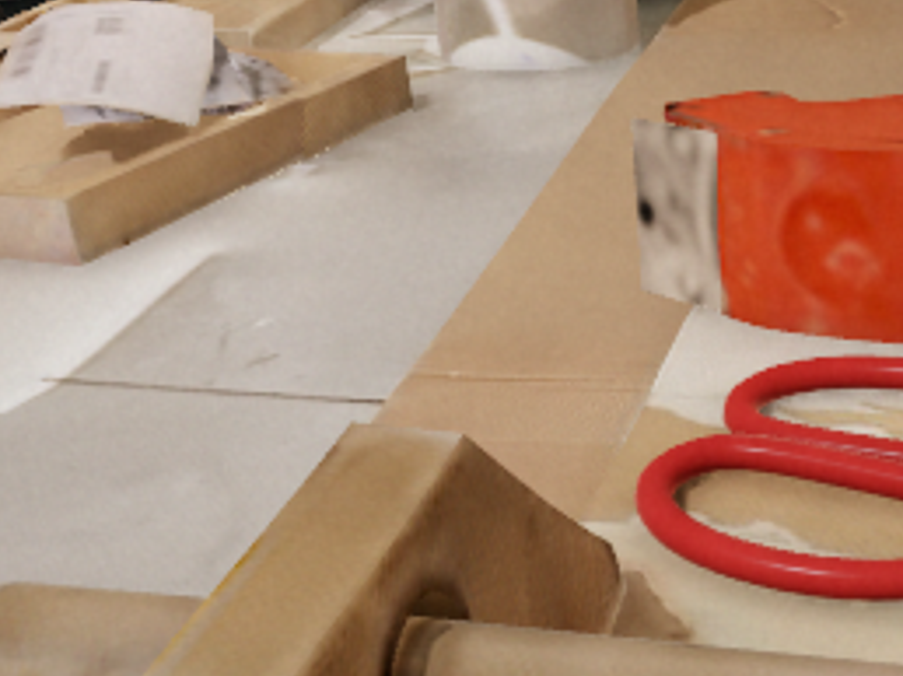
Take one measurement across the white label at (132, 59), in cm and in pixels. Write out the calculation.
Actual size ≈ 8.9 cm
Edge pixels: (8, 49), (212, 66)
Size in pixels = √((212 - 8)² + (66 - 49)²) = 205 px
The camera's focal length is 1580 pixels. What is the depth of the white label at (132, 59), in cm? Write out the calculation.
Depth = focal length · actual size / size in pixels = 1580 · 8.9 / 205 = 68.6 cm
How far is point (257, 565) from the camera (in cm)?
22.2
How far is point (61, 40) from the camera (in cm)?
71.4
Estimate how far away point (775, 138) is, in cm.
44.2
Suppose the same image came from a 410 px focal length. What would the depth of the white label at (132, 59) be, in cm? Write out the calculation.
Depth = focal length · actual size / size in pixels = 410 · 8.9 / 205 = 17.8 cm
